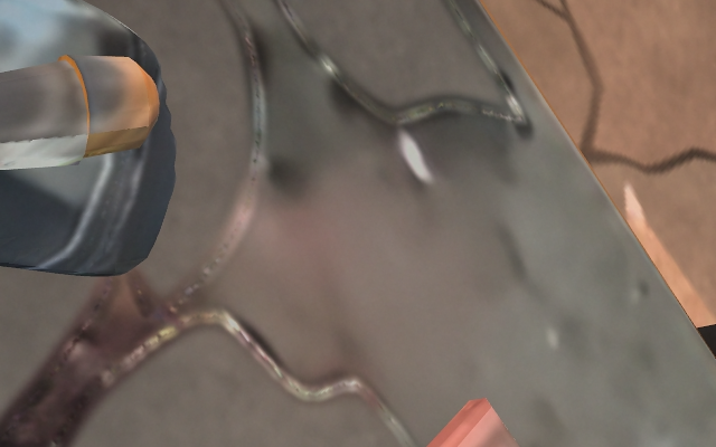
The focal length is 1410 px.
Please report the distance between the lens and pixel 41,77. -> 33.9 cm
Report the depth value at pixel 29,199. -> 34.9 cm
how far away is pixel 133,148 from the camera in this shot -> 35.7 cm
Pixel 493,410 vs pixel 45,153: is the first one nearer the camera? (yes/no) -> No
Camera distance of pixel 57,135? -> 33.8 cm
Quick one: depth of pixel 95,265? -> 36.0 cm
